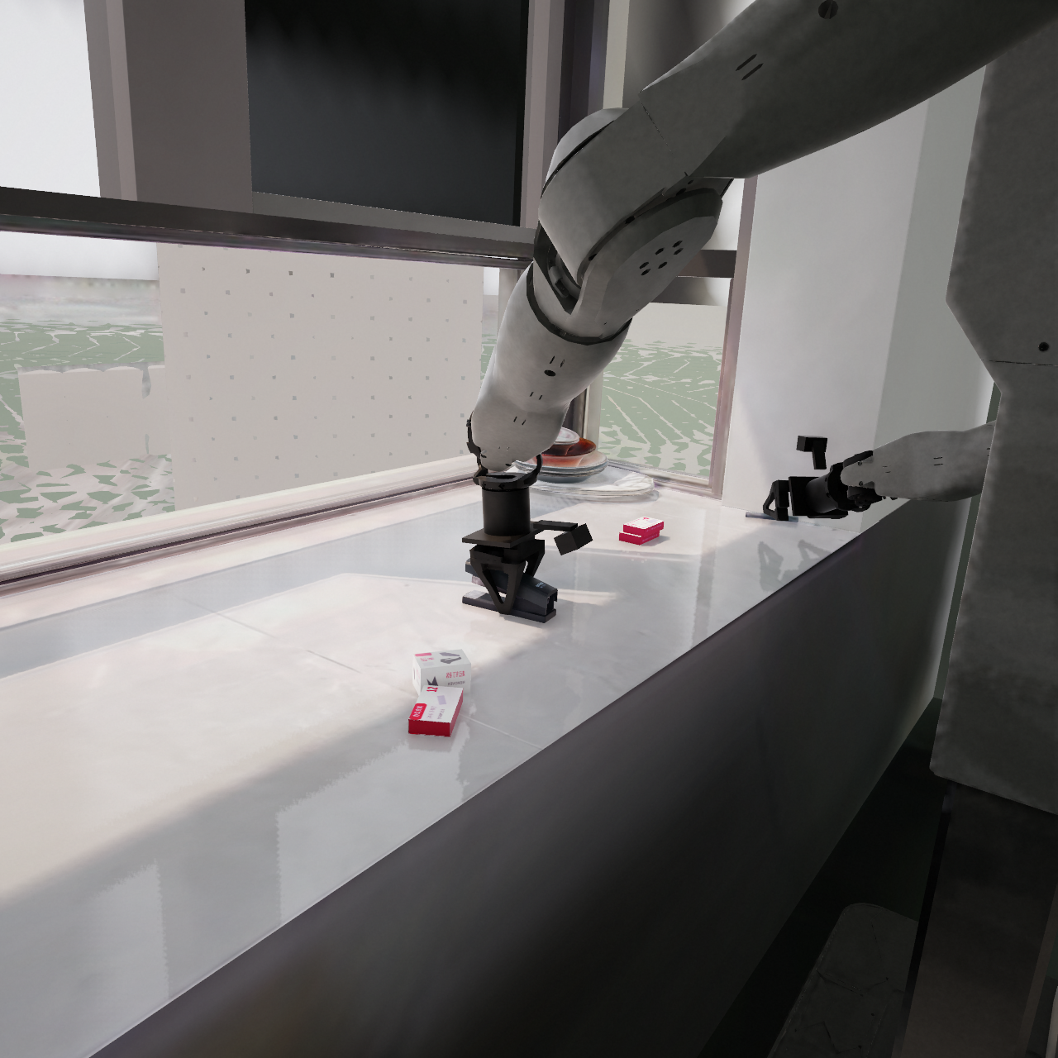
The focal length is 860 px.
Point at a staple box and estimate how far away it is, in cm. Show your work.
Location: (431, 699)
Edges: (413, 708), (458, 712)
Size in pixels = sqrt((458 - 413)^2 + (712 - 708)^2) = 45 px
True size: about 4.2 cm
Depth = focal length * true size / size in pixels = 860 * 4.2 / 45 = 80.3 cm
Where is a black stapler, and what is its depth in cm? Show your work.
Location: (531, 594)
Edges: (530, 619), (543, 582)
Size in pixels = sqrt((543 - 530)^2 + (619 - 582)^2) = 39 px
True size: about 4.8 cm
Depth = focal length * true size / size in pixels = 860 * 4.8 / 39 = 105.8 cm
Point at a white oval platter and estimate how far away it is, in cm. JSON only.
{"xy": [602, 485], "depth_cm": 166.6}
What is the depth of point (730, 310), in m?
1.603
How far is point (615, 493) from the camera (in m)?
1.668
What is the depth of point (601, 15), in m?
1.661
